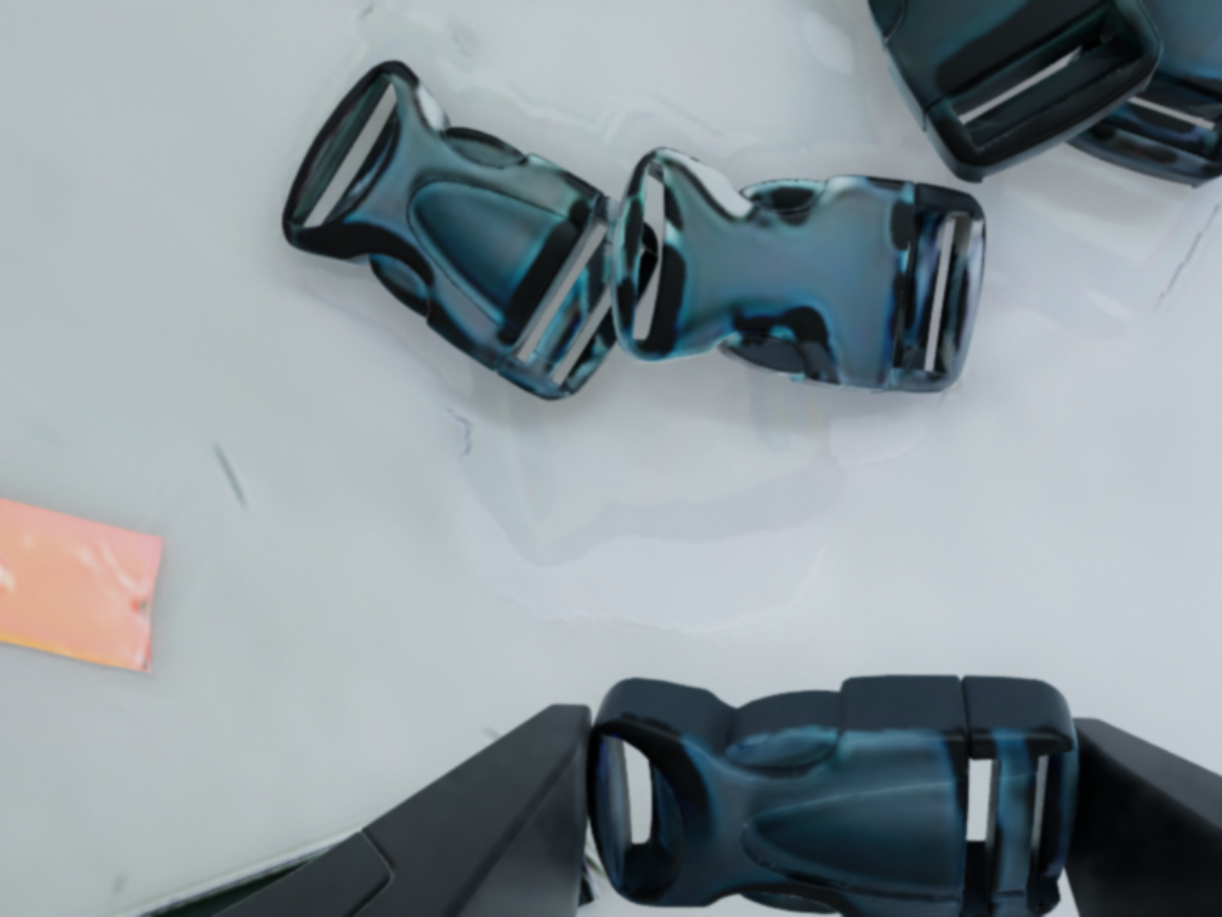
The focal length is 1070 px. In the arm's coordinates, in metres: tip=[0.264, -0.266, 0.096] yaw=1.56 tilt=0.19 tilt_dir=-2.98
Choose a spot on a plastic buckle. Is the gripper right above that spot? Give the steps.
Plastic buckle: pixel (840, 298)
Where the gripper would land: (782, 660)
Offset right in the image ≈ 0.005 m
Offset up in the image ≈ 0.050 m
Image right, in the arm's axes = (cos(yaw), sin(yaw)) = (cos(1.56), sin(1.56)) = (0.011, 1.000)
Image up, in the arm's axes = (-sin(yaw), cos(yaw)) = (-1.000, 0.011)
Move = offset right × image right + offset up × image up = 0.005 × (0.011, 1.000) + 0.050 × (-1.000, 0.011) = (-0.050, 0.006) m
Target = tip + move = (0.264, -0.266) + (-0.050, 0.006) = (0.214, -0.260) m
Distance to move = √((-0.050)² + 0.006²) = 0.050 m
Lined up (within 0.02 m)? 0.050 ≥ 0.02, so no
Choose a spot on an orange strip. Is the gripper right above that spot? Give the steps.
Orange strip: pixel (85, 613)
Where the gripper would land: (782, 660)
Offset right in the image ≈ -0.097 m
Offset up in the image ≈ 0.004 m
Image right, in the arm's axes = (cos(yaw), sin(yaw)) = (cos(1.56), sin(1.56)) = (0.011, 1.000)
Image up, in the arm's axes = (-sin(yaw), cos(yaw)) = (-1.000, 0.011)
Move = offset right × image right + offset up × image up = -0.097 × (0.011, 1.000) + 0.004 × (-1.000, 0.011) = (-0.005, -0.097) m
Target = tip + move = (0.264, -0.266) + (-0.005, -0.097) = (0.259, -0.363) m
Distance to move = √((-0.005)² + (-0.097)²) = 0.097 m
Lined up (within 0.02 m)? 0.097 ≥ 0.02, so no
